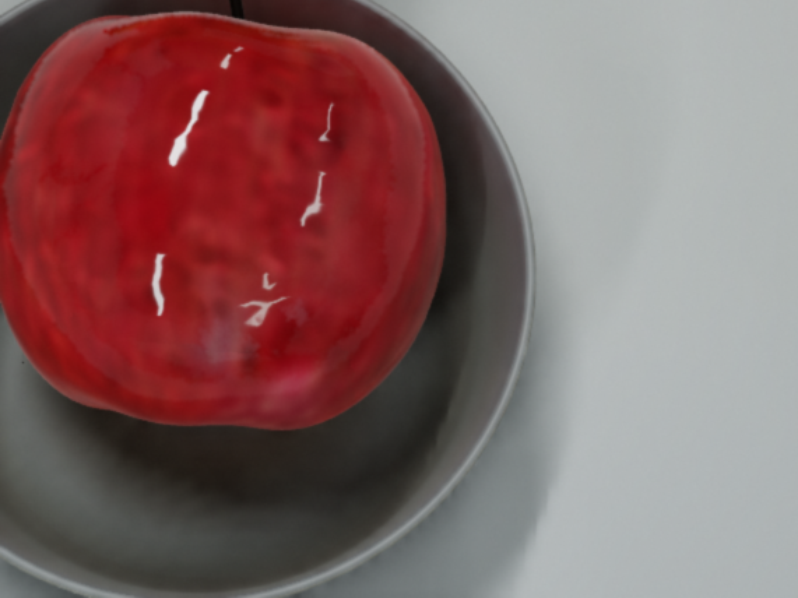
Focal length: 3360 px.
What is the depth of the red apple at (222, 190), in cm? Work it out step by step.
Actual span ≈ 6.9 cm
Endpoints: (222, 15), (222, 424)
Span in the image = 424 − 15 = 409 px
Distance from the camera = focal length × actual span ÷ span in the image = 3360 × 6.9 ÷ 409 = 56.7 cm
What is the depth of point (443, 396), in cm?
62.2
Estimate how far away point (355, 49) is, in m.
0.575
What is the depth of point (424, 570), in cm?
61.9
